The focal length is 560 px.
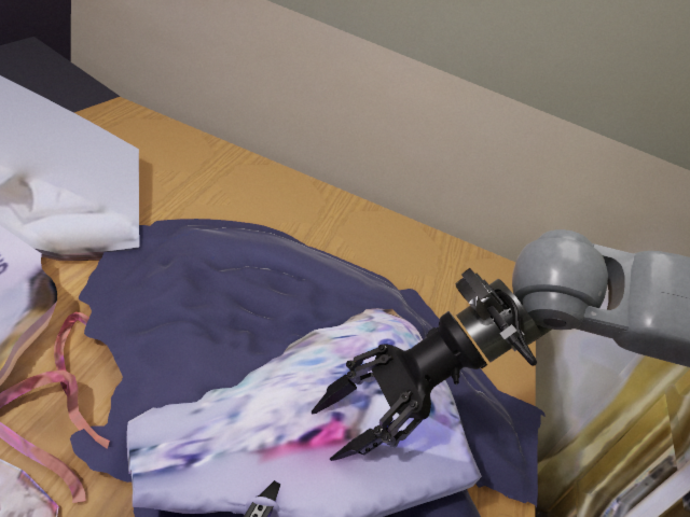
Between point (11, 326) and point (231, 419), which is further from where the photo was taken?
point (11, 326)

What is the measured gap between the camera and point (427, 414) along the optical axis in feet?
1.962

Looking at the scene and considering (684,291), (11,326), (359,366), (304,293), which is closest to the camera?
(684,291)

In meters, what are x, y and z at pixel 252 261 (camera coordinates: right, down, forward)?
(-0.152, 0.005, 0.930)

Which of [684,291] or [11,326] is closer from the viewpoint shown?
[684,291]

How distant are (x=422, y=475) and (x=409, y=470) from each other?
1.6 cm

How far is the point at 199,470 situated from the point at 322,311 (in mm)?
343

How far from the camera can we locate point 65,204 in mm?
926

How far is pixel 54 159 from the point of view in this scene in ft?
3.224

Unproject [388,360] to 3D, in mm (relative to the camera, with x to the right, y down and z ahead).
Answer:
(49, 113, 626)

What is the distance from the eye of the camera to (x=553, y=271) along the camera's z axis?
1.817 feet

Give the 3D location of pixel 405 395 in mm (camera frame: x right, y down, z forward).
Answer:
(64, 145, 593)

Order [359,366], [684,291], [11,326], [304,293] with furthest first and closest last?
[304,293], [11,326], [359,366], [684,291]

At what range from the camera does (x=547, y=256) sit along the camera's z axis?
1.848 ft

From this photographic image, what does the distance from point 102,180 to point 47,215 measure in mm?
126

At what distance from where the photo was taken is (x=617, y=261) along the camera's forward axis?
0.583 metres

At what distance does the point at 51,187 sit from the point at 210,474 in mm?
602

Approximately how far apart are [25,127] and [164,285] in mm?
454

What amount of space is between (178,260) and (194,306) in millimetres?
99

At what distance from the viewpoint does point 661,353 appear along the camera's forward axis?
1.868 feet

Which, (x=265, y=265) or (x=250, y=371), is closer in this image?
(x=250, y=371)

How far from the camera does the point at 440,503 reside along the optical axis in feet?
2.225

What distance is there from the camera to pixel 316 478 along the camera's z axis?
1.960ft
